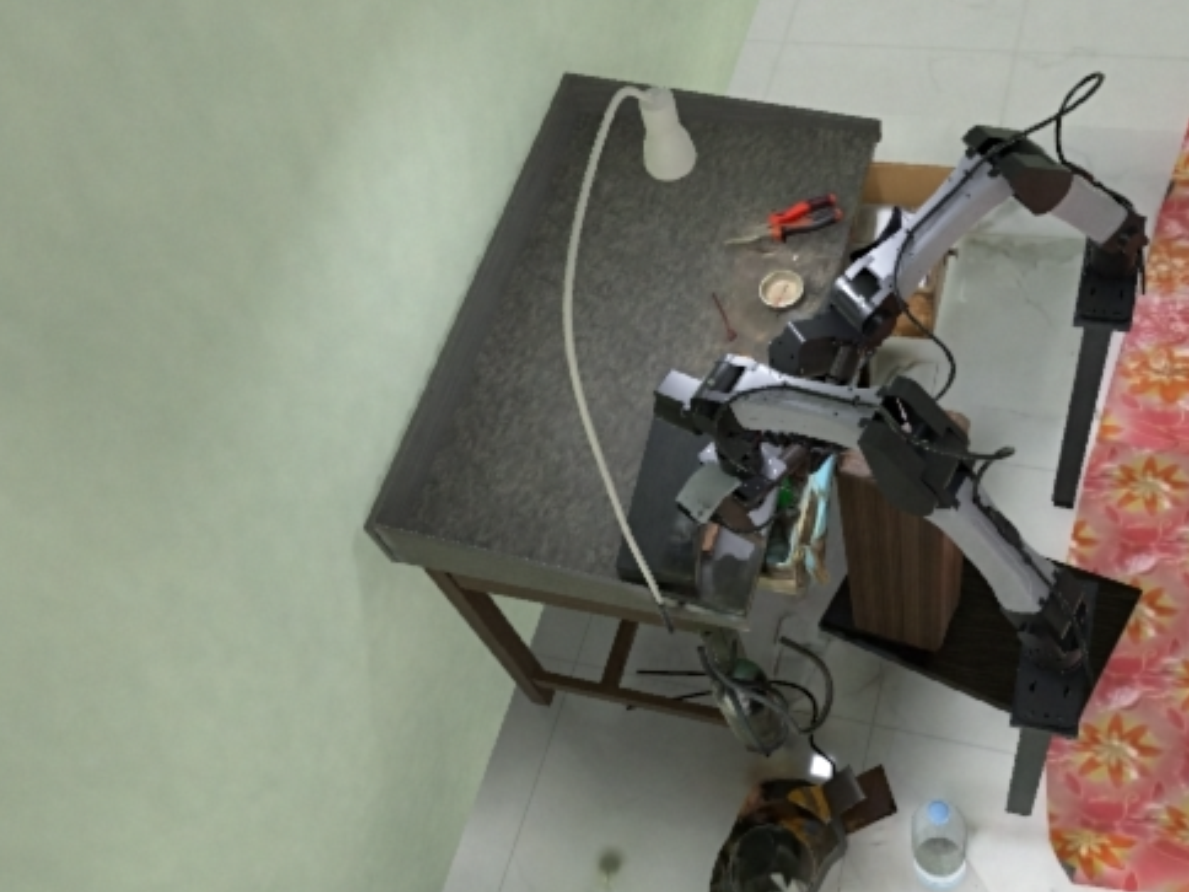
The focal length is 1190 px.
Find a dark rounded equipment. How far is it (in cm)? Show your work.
Pixel: (772, 819)
Opposite edges: (744, 803), (825, 877)
Size in the image = √((825 - 744)² + (877 - 803)²) = 110 px
Real size ≈ 19.1 cm
Distance = focal length × real size / size in the image = 1190 × 19.1 / 110 = 206.6 cm
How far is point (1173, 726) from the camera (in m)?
2.097
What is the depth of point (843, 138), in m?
2.011
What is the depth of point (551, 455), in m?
1.805
